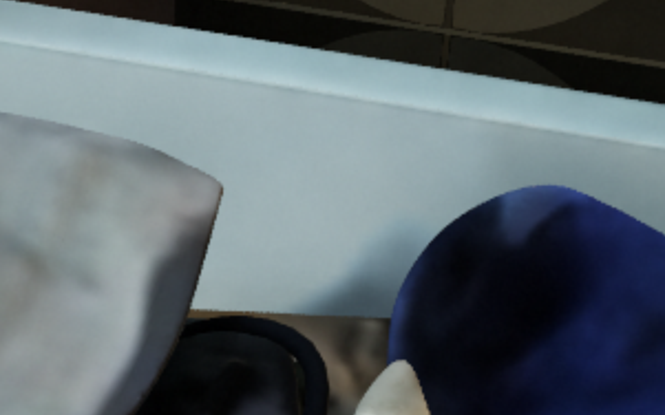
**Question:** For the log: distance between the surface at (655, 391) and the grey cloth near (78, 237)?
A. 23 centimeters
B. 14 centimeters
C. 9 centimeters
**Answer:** C

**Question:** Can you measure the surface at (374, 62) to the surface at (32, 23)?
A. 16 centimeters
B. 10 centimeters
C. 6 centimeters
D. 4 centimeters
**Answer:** C

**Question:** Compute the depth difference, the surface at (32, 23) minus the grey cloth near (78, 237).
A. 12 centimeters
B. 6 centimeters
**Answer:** B

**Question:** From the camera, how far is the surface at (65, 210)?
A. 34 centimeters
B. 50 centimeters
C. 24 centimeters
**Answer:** C

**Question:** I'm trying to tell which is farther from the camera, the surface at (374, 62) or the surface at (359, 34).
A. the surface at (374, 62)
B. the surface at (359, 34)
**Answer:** B

